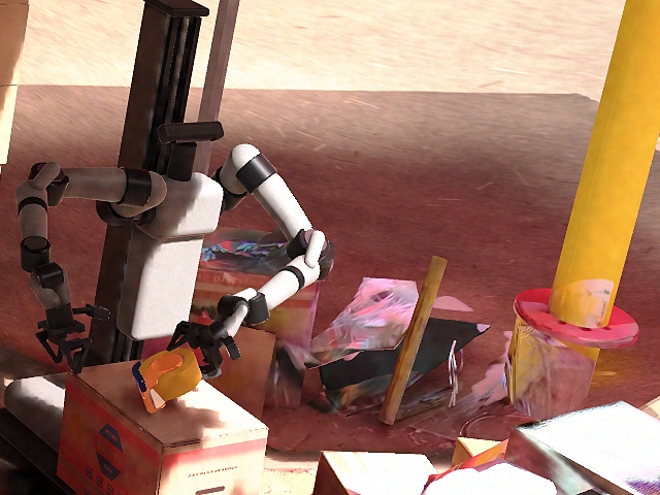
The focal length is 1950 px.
Query: So how far away from us is the wooden stick at (429, 290) in this picture? Measure in meters. Leave out the unit.
Result: 5.45
Query: distance from the wooden stick at (429, 290) to the surface at (267, 387)? Measure in meters. Leave out the unit.
Result: 0.53
Query: How much distance separates the camera from the pink plastic bag at (354, 331)? Measure in meters. Leave out the unit.
Result: 5.45
Query: Tell me the distance from the viewpoint to the surface at (267, 387). Measure in meters. Leave out the unit.
Result: 5.48
Query: Kindly provide the distance between the pink plastic bag at (354, 331) and the surface at (225, 482). Measure in meters. Leave out the unit.
Result: 1.26
Query: Check if the surface at (188, 288) is closer to camera than the surface at (601, 455).
Result: No
